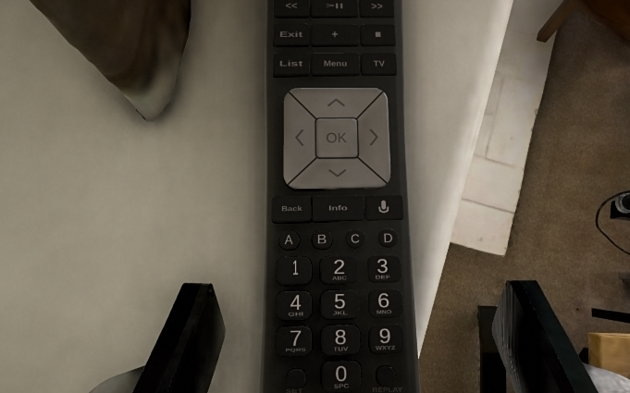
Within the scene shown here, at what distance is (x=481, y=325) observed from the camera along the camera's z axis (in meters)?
1.146

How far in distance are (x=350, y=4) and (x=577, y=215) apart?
1.471 metres

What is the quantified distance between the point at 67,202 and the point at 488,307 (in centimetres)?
121.9

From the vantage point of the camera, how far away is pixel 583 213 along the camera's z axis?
1.314 metres

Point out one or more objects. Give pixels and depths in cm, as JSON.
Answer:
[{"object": "black remote control", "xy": [321, 58], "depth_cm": 13.5}, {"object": "brown stone", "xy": [129, 23], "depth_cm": 13.4}]

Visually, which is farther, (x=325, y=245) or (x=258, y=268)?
(x=258, y=268)

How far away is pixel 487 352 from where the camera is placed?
1116mm

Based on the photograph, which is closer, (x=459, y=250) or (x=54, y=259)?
(x=54, y=259)

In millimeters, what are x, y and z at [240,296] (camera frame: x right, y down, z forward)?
(-27, 37, 150)

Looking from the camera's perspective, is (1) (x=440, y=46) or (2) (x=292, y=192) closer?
(2) (x=292, y=192)

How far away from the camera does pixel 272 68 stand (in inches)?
5.40

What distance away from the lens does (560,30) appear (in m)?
1.447

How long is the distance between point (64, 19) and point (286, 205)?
7.2 centimetres

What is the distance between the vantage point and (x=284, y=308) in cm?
11.6

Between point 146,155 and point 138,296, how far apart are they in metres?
0.052

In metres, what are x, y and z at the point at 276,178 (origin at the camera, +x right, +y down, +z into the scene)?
(-0.011, -0.005, 0.128)

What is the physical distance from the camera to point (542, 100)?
4.596 feet

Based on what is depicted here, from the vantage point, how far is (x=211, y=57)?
168mm
